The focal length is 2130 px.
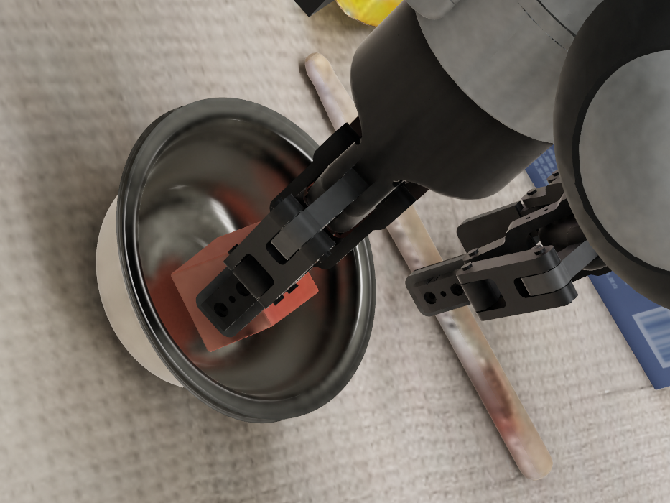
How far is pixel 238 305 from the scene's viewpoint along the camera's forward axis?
0.829 metres

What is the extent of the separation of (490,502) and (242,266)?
0.925ft

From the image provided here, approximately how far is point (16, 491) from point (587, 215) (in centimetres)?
29.3

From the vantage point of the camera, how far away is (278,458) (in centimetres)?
92.2

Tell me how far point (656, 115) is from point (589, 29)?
0.144 feet

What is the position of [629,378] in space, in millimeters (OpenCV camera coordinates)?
(159, 69, 1154)

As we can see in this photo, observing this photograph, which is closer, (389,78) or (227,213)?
(389,78)

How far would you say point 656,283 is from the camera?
0.606m

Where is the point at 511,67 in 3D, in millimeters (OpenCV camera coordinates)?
(59, -62, 712)

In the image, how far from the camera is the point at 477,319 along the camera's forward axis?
1.060 m

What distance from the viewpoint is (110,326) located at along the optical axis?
86.4 cm

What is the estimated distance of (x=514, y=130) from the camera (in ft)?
2.395

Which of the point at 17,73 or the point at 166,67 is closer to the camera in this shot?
the point at 17,73

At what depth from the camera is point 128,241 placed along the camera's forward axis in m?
0.816

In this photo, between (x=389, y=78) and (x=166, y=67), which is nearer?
(x=389, y=78)

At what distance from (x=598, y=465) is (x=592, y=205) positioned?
524mm

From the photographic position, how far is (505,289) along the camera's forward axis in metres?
0.931
